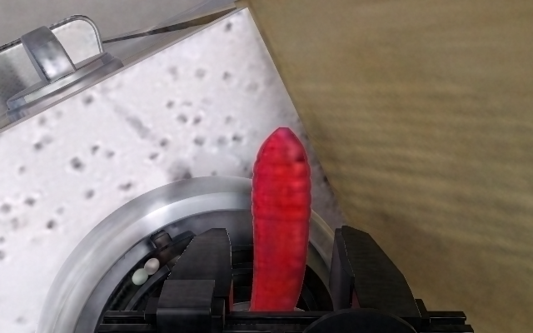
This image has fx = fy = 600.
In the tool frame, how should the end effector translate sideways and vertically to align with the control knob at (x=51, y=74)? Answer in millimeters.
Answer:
Go 93 millimetres left and 51 millimetres up.
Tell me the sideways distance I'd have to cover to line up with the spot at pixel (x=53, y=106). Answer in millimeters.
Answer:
Probably 80 millimetres left.
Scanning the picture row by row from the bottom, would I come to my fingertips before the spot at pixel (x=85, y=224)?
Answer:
Yes.
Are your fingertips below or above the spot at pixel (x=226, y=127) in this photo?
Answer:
The fingertips appear below the spot at pixel (x=226, y=127) in the photo.
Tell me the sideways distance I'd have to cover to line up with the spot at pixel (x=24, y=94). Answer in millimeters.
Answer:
Probably 105 millimetres left.
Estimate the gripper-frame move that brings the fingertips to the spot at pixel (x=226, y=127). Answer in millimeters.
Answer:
It's 21 millimetres left, 32 millimetres up and 49 millimetres forward.
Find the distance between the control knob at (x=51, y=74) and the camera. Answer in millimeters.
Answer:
Estimated at 245 millimetres.
